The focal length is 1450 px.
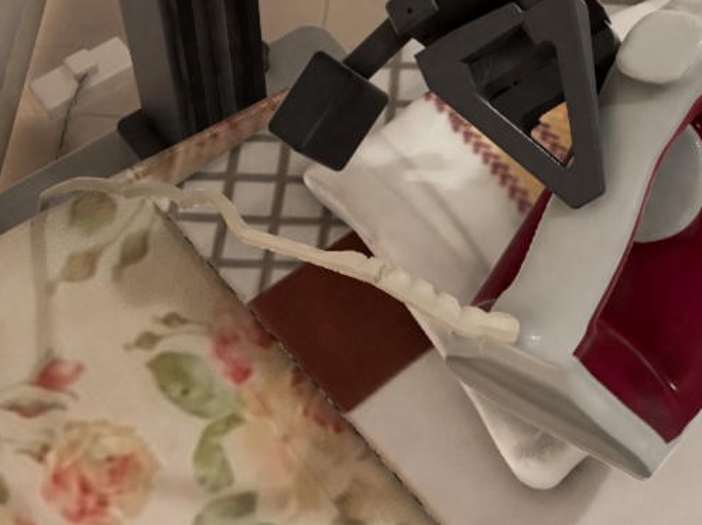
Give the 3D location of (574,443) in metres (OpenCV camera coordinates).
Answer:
(0.096, 0.078, 0.624)

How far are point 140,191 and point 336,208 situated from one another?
0.12 meters

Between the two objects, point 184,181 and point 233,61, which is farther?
point 233,61

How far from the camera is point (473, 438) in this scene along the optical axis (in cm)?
68.0

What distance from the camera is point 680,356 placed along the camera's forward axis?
60.1 centimetres

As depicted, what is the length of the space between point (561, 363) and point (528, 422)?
0.317 feet

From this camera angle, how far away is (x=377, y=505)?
2.194 ft

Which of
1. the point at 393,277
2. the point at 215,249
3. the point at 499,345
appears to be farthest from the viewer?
the point at 215,249

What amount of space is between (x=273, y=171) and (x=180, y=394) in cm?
13.3

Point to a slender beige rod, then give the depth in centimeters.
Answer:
[475,322], 54.6 centimeters

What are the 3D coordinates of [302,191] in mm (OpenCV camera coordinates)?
(-25, -37, 751)

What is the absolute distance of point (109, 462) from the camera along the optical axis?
681 millimetres

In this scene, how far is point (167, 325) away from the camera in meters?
0.72

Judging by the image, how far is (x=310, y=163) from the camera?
2.491 ft

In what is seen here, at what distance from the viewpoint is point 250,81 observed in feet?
4.73

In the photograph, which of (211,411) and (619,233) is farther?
(211,411)

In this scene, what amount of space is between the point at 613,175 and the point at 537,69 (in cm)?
7.6

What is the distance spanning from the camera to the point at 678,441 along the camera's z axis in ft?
1.96
